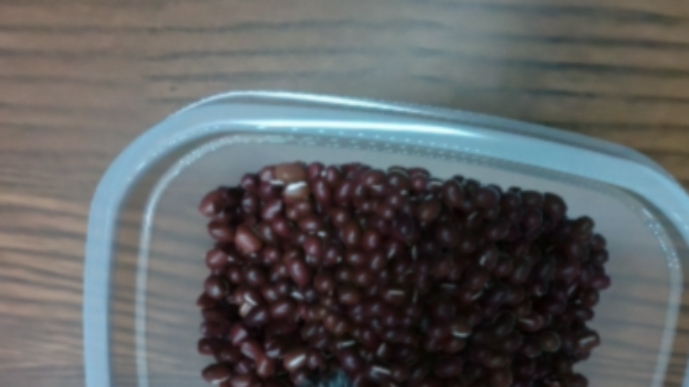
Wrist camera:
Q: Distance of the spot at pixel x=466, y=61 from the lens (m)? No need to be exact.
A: 0.17 m.
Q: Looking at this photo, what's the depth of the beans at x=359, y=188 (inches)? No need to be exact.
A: 6 in.
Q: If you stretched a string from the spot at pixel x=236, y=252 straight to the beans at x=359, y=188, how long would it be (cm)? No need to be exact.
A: 5 cm.
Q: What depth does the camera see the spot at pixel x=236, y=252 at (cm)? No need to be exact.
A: 16 cm.
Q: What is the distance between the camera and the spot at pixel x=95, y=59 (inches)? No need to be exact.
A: 8 in.
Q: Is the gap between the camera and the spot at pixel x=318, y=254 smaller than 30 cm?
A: Yes.
